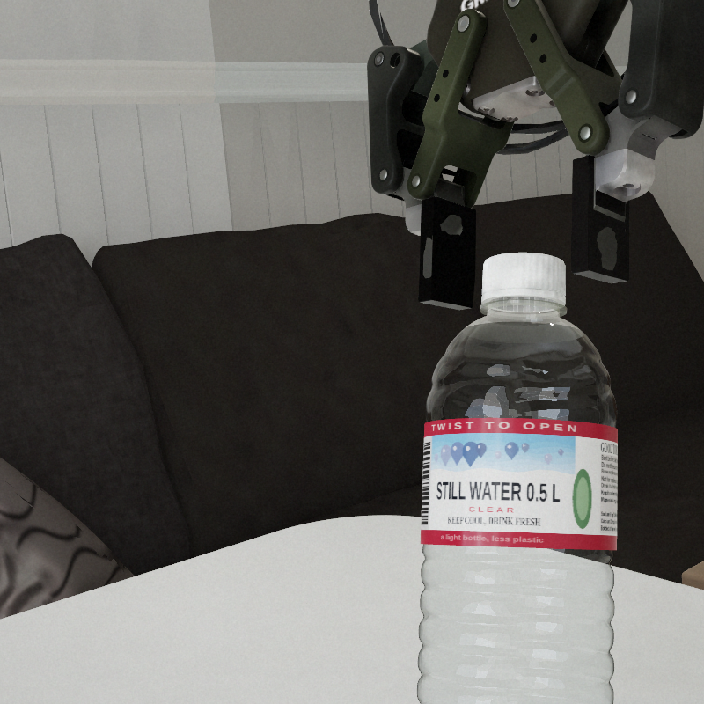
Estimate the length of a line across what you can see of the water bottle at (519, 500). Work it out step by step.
True span ≈ 6.2 cm
Endpoints: (421, 499), (616, 502)
Apparent span = √((616 − 421)² + (502 − 499)²) = 195 px
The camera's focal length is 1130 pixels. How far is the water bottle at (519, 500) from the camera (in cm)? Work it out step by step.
Depth = focal length × true span / apparent span = 1130 × 6.2 / 195 = 35.9 cm
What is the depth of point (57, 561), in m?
1.446
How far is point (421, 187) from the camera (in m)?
0.407
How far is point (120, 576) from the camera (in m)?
1.556
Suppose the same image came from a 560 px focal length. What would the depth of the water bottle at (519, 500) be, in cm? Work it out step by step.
Depth = focal length × true span / apparent span = 560 × 6.2 / 195 = 17.8 cm
